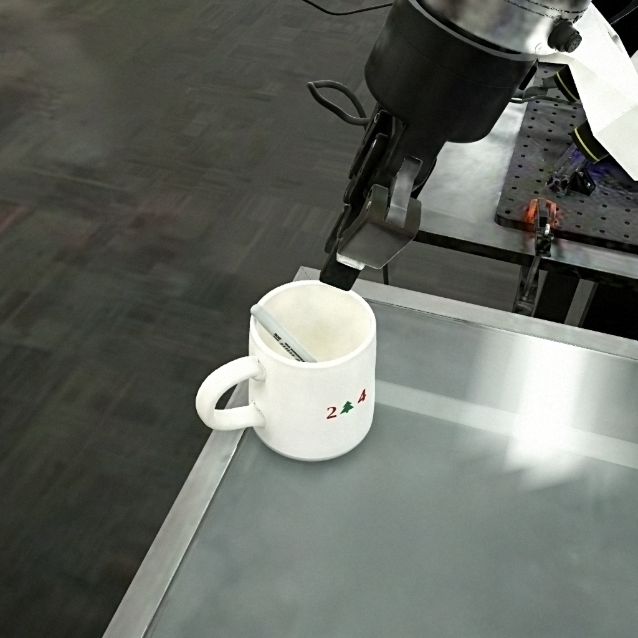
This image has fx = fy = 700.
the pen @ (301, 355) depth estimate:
50.7 cm
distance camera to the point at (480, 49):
31.1 cm
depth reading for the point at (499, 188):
83.2 cm
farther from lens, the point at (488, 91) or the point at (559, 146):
the point at (559, 146)
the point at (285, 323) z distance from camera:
54.3 cm
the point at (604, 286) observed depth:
82.6 cm
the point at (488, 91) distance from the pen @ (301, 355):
24.2 cm
